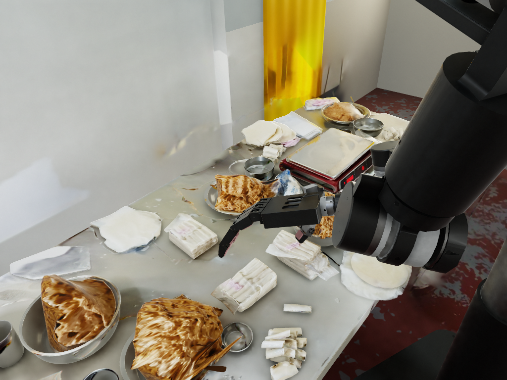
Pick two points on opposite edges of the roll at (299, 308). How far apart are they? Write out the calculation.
Actual span ≈ 7.6 cm
Endpoints: (283, 307), (311, 309)
Apparent span = √((311 − 283)² + (309 − 307)²) = 28 px
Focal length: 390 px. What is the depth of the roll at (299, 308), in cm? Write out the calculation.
Depth = focal length × actual span / apparent span = 390 × 7.6 / 28 = 105.9 cm
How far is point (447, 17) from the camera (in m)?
0.365
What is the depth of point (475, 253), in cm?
239.4
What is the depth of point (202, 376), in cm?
89.9
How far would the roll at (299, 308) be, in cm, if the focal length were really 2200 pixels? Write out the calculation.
Depth = focal length × actual span / apparent span = 2200 × 7.6 / 28 = 597.1 cm
